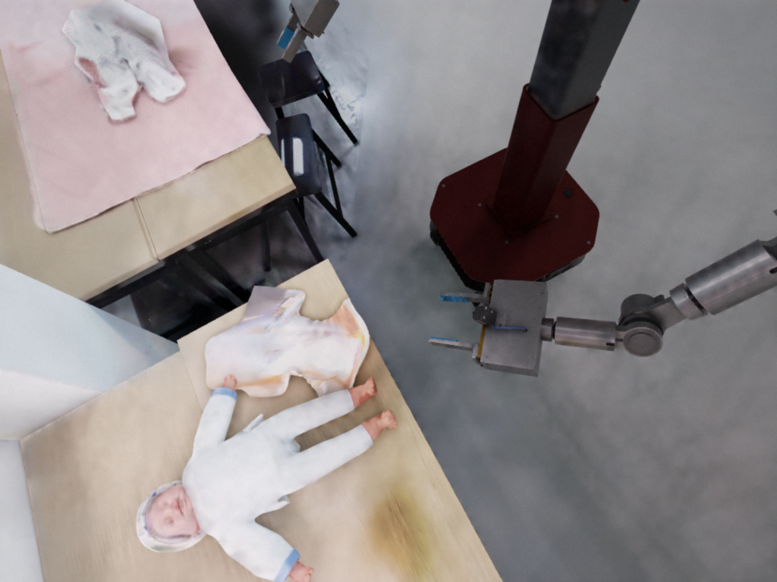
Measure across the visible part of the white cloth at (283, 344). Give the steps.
True size ≈ 35.1 cm
Edge pixels: (214, 336), (365, 354)
Apparent size = √((365 - 214)² + (354 - 336)²) = 152 px
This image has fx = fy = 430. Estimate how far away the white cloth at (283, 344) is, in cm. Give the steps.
Depth = focal length × true size / apparent size = 430 × 35.1 / 152 = 99.3 cm
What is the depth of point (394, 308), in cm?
178.0
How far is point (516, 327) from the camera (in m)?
0.654
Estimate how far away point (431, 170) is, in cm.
201.5
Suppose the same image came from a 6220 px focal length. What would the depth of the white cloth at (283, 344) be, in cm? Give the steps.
Depth = focal length × true size / apparent size = 6220 × 35.1 / 152 = 1436.3 cm
